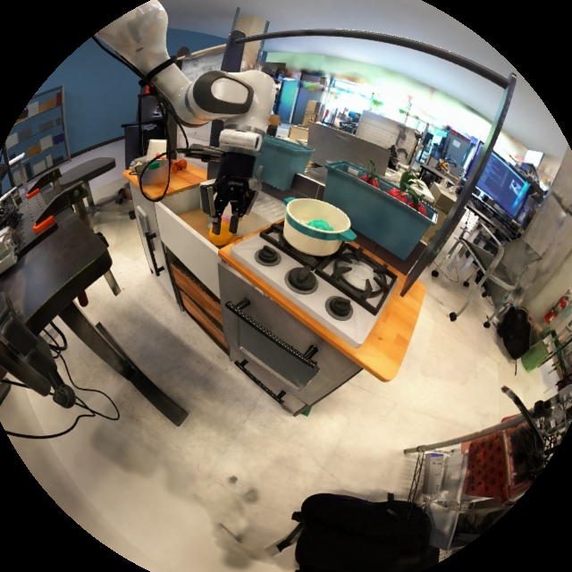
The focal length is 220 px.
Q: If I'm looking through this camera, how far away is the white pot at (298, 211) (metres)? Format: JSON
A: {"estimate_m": 0.434}
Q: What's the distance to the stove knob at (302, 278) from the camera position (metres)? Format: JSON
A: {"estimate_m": 0.349}
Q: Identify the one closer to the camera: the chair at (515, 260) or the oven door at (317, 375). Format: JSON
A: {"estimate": "oven door"}
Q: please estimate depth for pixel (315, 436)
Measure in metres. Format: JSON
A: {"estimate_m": 0.681}
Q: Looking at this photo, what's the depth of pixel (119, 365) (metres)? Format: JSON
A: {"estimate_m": 0.558}
